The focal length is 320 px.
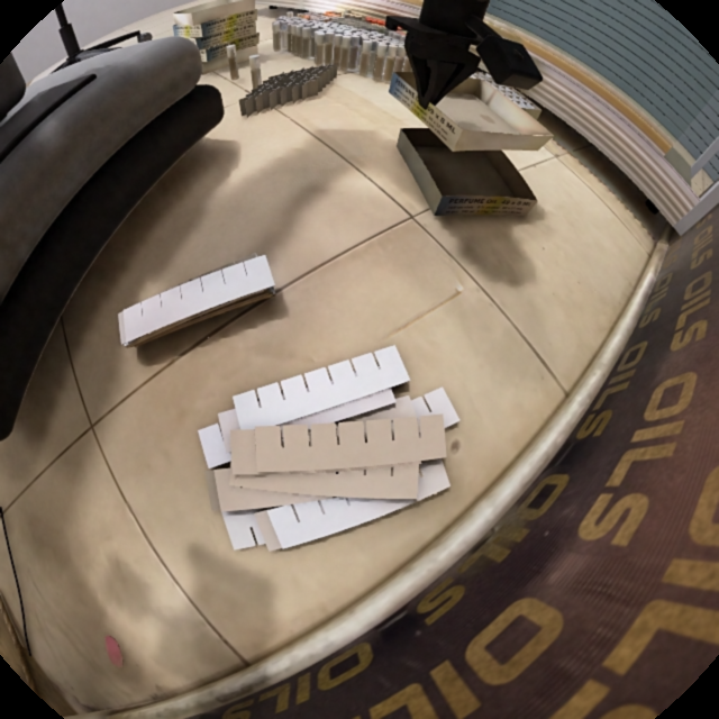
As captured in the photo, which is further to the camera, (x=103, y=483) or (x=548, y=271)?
(x=548, y=271)

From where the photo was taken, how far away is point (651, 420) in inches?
6.32

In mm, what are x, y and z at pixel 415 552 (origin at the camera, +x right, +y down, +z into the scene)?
(46, 158, 228)

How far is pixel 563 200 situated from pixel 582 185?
0.108 metres

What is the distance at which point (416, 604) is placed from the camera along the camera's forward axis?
0.619 feet

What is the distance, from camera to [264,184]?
336 mm

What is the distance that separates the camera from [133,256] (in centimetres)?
29.0

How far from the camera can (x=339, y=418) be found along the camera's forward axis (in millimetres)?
248

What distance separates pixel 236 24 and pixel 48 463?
86.0cm

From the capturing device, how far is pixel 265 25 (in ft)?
2.068

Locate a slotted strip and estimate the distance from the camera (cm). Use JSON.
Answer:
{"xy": [265, 445], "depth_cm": 22.1}

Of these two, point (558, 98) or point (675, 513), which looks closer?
point (675, 513)

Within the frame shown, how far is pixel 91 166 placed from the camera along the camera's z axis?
186 mm

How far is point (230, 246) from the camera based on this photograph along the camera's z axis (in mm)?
303

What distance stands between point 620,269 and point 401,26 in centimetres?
44.2

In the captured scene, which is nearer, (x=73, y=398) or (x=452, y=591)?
(x=452, y=591)

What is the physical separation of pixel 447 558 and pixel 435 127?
0.410 metres

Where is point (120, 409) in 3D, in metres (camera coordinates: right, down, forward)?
(-0.222, 0.046, 0.238)
